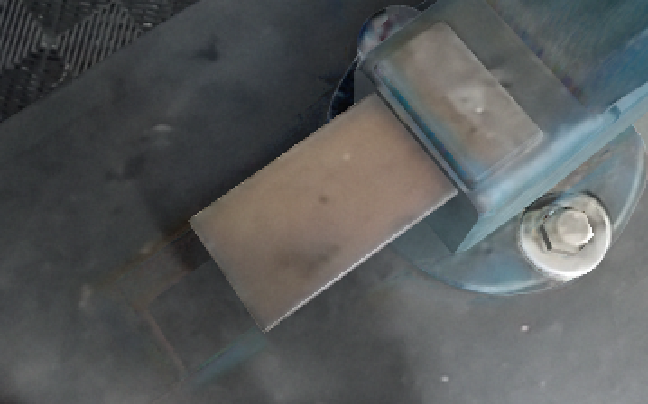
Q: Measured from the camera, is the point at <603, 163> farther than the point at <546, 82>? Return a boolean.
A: true
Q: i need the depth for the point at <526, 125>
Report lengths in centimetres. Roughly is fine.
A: 20 cm
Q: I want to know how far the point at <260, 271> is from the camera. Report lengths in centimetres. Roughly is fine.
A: 19 cm
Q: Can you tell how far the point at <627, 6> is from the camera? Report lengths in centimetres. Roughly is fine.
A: 18 cm
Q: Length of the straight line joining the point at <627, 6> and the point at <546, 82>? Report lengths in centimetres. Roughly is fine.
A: 3 cm
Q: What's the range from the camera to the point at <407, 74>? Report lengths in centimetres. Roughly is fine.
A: 20 cm
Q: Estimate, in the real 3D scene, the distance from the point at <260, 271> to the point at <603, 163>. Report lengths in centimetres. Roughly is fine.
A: 13 cm
